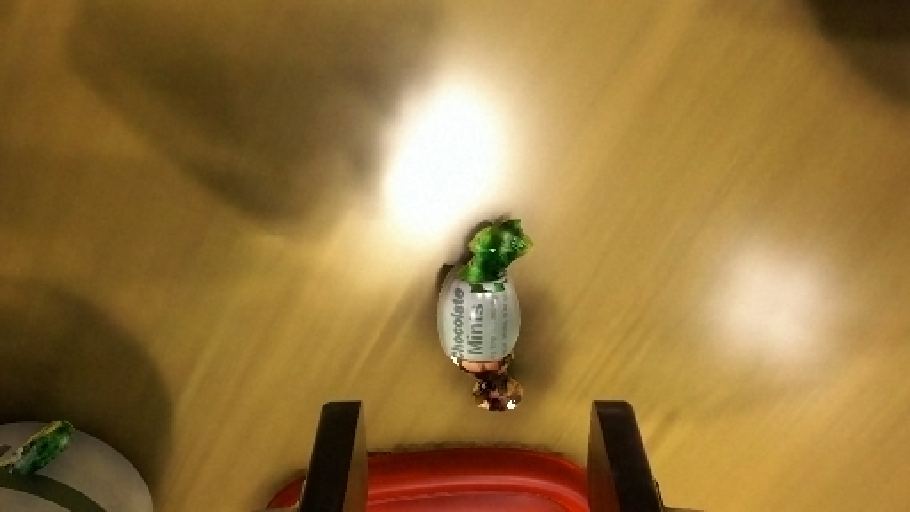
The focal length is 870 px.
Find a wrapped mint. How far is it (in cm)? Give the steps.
Position in the image: (480, 345)
Edge pixels: (437, 309), (520, 316)
Apparent span = sqrt((520 - 437)**2 + (316 - 309)**2) = 83 px
Actual span ~ 2.1 cm
Distance = focal length * actual span / apparent span = 870 * 2.1 / 83 = 22.0 cm
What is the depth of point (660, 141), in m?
0.213
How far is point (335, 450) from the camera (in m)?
0.142
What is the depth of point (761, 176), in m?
0.217
